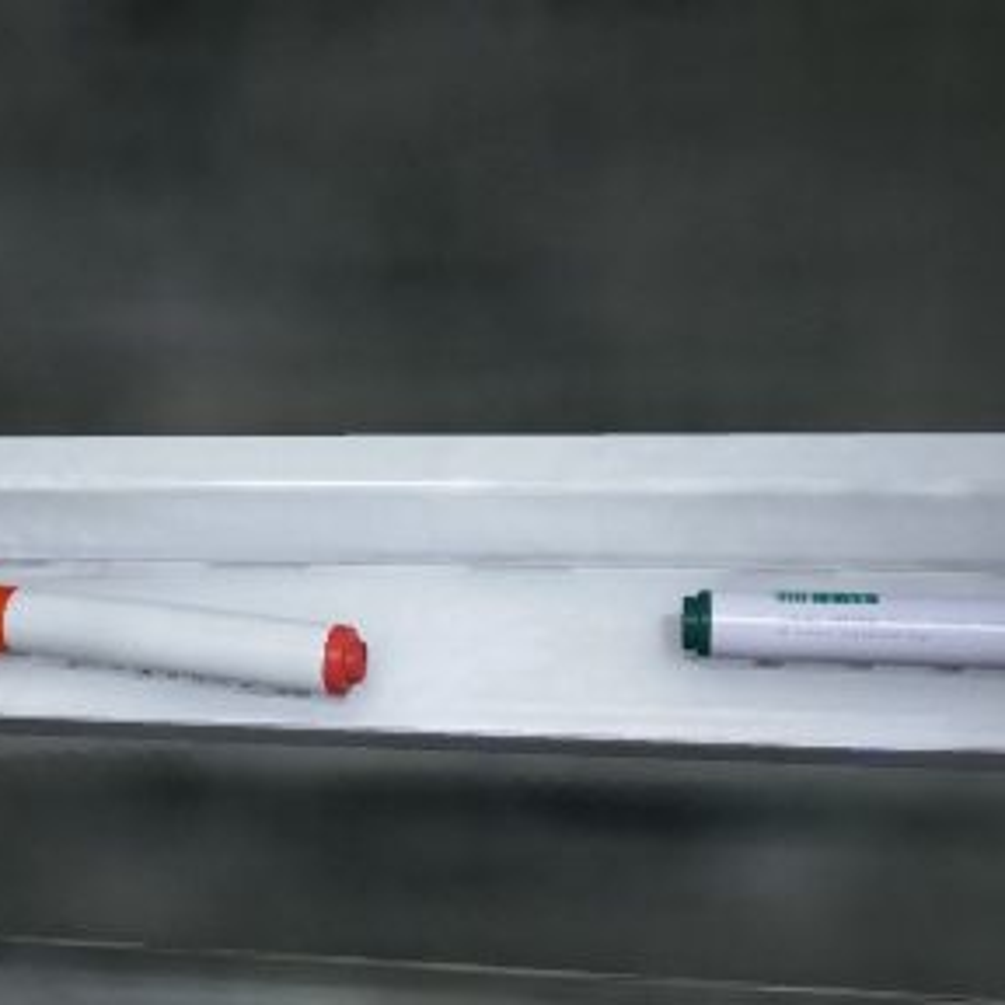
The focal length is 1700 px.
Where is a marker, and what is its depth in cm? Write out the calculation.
Pixel: (776, 612)
Edges: (913, 666), (916, 593)
Size in pixels = √((916 − 913)² + (666 − 593)²) = 73 px
Actual size ≈ 1.7 cm
Distance from the camera = focal length × actual size / size in pixels = 1700 × 1.7 / 73 = 39.6 cm
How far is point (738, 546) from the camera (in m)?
0.437
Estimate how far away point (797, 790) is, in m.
0.892
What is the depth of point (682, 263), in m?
0.719
